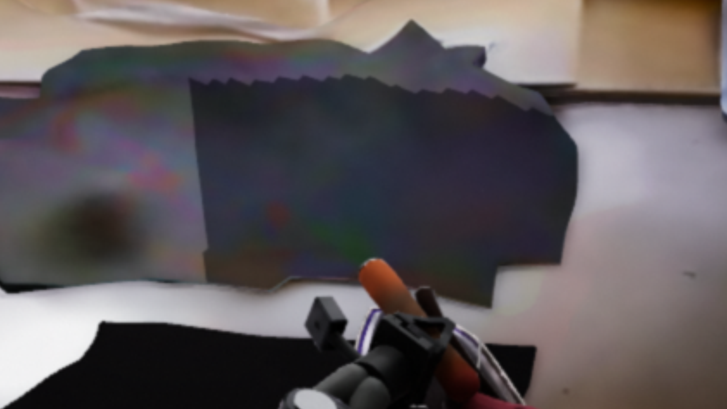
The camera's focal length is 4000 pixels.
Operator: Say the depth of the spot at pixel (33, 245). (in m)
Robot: 4.48
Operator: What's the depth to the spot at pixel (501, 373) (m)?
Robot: 4.27
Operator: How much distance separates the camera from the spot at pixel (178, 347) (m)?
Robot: 4.41
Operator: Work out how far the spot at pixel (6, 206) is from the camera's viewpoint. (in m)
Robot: 4.50
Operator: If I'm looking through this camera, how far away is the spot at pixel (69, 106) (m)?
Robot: 4.62
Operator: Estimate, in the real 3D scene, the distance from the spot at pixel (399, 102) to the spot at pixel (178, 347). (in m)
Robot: 0.40
